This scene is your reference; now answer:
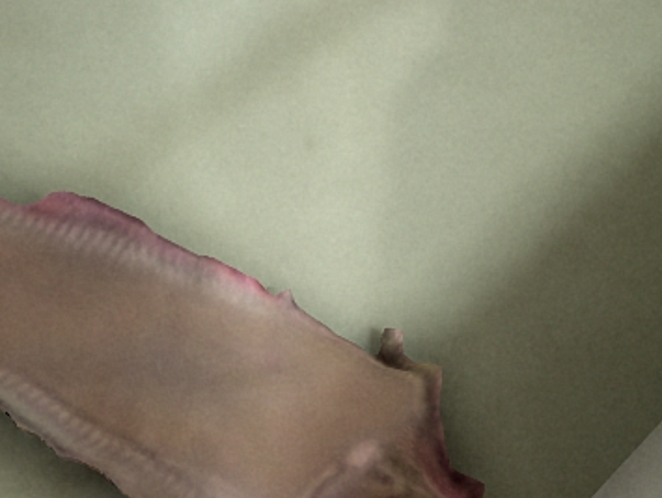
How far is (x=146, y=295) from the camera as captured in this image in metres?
0.175

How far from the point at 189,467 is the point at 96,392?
18 mm

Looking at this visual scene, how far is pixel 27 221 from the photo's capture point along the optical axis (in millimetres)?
175

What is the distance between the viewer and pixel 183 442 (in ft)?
0.523

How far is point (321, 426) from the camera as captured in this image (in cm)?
17.4

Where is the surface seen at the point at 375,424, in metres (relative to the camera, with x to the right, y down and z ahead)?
(0.007, 0.027, 0.171)

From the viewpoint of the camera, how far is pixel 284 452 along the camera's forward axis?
0.170 meters

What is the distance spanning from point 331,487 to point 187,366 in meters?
0.029

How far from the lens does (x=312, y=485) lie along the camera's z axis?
0.543 feet

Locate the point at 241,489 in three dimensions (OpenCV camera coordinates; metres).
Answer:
(-0.013, 0.035, 0.161)

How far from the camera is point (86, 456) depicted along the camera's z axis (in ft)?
0.512

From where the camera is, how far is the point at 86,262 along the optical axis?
0.175m

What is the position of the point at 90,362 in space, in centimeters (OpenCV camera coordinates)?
(-3.6, 1.7, 16.5)

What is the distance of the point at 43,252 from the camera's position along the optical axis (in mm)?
174
